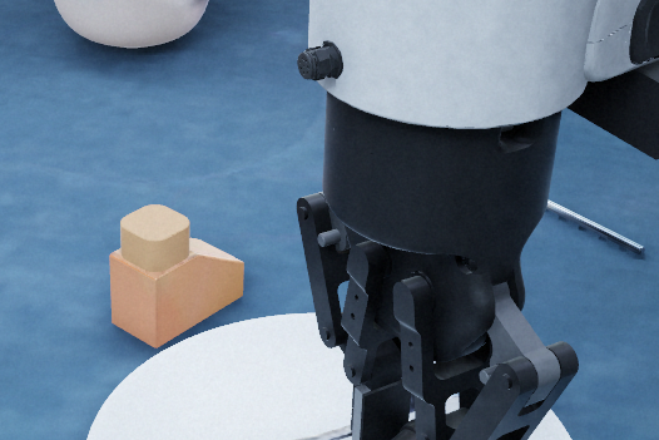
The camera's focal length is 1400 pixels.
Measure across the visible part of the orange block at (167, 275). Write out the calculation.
Physical size: about 5.9 cm
Edges: (124, 330), (196, 239)
Size in the image = sqrt((196 - 124)^2 + (330 - 239)^2) = 116 px
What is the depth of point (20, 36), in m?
0.94
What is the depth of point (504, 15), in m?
0.39
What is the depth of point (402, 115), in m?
0.41
